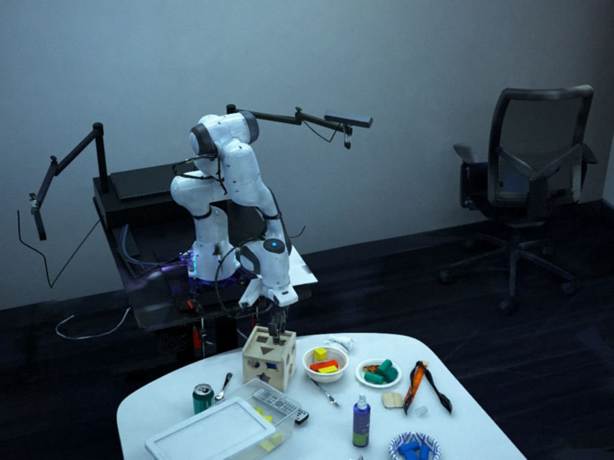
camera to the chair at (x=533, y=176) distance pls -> 4.52 m
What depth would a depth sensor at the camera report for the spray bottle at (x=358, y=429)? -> 2.83 m
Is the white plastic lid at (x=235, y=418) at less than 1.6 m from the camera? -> no
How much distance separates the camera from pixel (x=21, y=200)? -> 4.37 m
